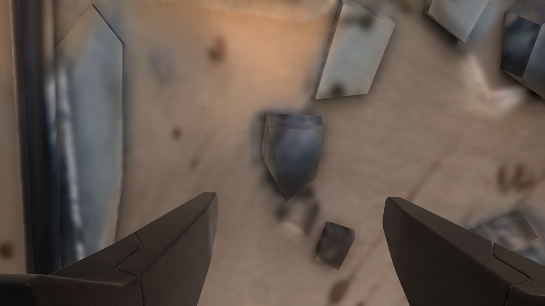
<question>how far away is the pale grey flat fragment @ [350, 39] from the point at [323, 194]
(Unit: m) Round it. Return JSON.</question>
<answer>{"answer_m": 0.07}</answer>
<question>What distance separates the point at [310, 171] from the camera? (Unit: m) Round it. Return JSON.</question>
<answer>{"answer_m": 0.16}</answer>
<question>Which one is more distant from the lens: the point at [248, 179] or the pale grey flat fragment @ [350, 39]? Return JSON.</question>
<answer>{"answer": "point at [248, 179]"}</answer>
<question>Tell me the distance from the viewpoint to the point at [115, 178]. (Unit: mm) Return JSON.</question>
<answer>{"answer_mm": 167}</answer>
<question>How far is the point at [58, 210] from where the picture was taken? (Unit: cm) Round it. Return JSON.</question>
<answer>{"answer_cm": 17}</answer>
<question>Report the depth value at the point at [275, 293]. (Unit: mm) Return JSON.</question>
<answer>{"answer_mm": 192}</answer>
